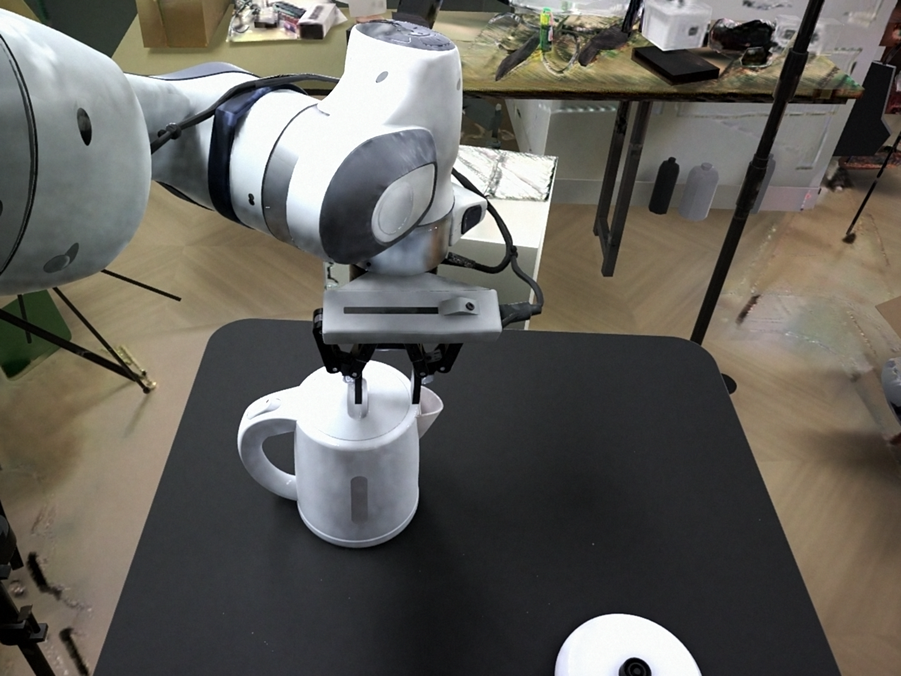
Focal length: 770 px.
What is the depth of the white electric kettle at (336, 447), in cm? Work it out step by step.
Actual size ≈ 18.3 cm
Opposite edges: (240, 422), (418, 469)
Size in the image = √((418 − 240)² + (469 − 422)²) = 184 px
Depth = focal length × actual size / size in the image = 770 × 18.3 / 184 = 76.6 cm
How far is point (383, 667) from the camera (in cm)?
71.6
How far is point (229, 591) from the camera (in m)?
0.764
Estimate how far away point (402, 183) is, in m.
0.489
